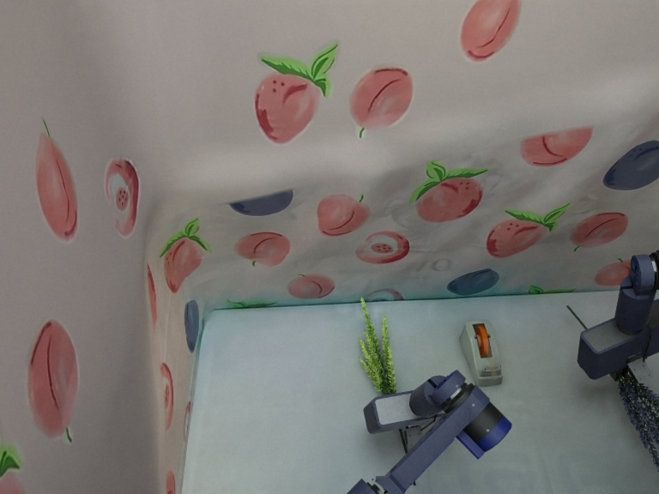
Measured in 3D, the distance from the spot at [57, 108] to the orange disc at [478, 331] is 839 millimeters.
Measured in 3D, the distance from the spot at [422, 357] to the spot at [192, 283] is 476 millimeters.
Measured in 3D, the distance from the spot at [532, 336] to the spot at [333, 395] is 423 millimeters.
